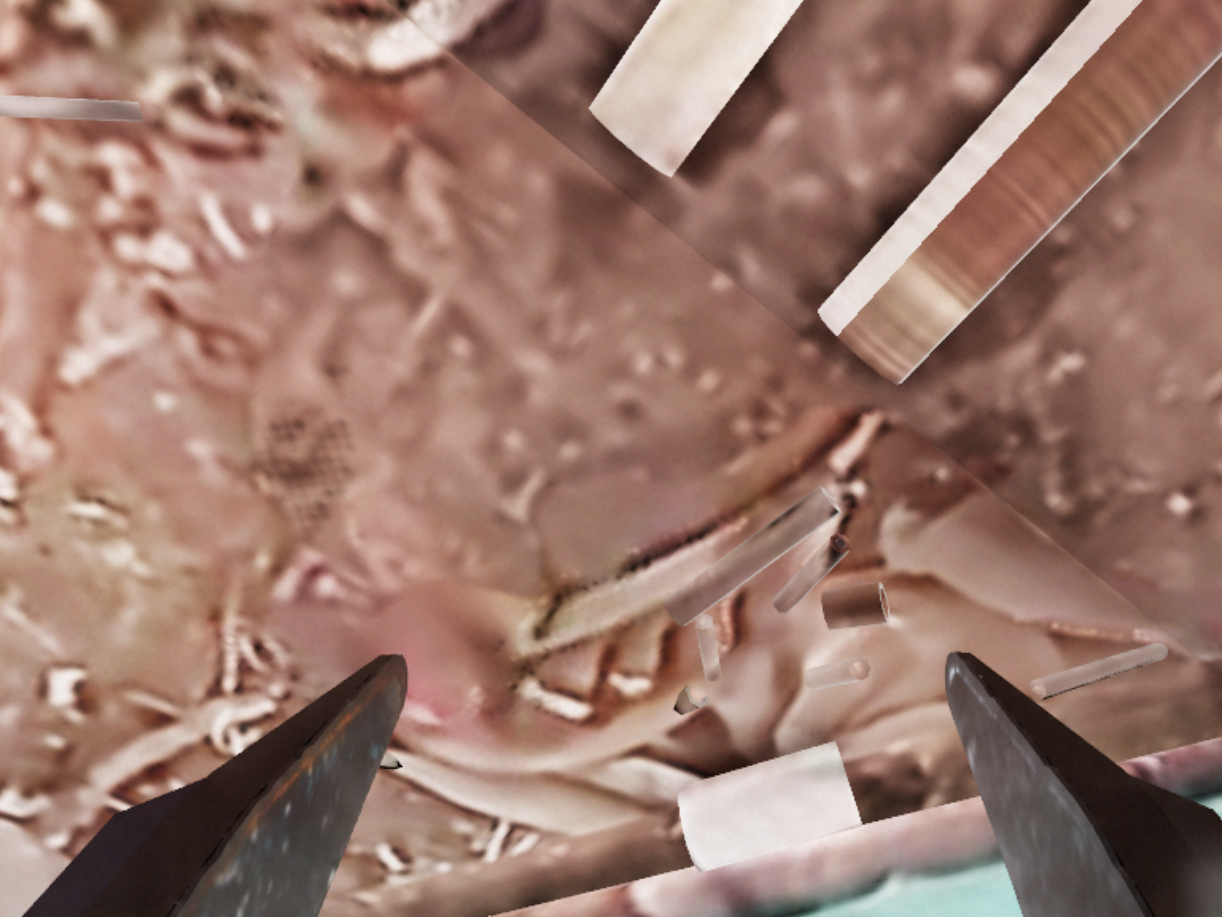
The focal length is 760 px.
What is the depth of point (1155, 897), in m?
0.058
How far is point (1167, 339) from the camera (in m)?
0.161
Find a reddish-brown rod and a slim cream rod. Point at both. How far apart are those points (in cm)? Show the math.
Reddish-brown rod: at (1060, 123), depth ~ 12.3 cm
Slim cream rod: at (675, 64), depth ~ 12.1 cm
Difference across the image ~ 6.3 cm
Depth difference = 12.3 - 12.1 = 0.2 cm
Straight-line distance = sqrt(difference across the image**2 + depth difference**2) = sqrt(6.3**2 + 0.2**2) = 6.3 cm
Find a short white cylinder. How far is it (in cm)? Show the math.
Position in the image: (796, 817)
Opposite edges: (684, 831), (849, 783)
Apparent size = sqrt((849 - 684)**2 + (831 - 783)**2) = 172 px
Real size ~ 4.3 cm
Distance = focal length * real size / apparent size = 760 * 4.3 / 172 = 19.0 cm
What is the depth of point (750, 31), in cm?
12.0
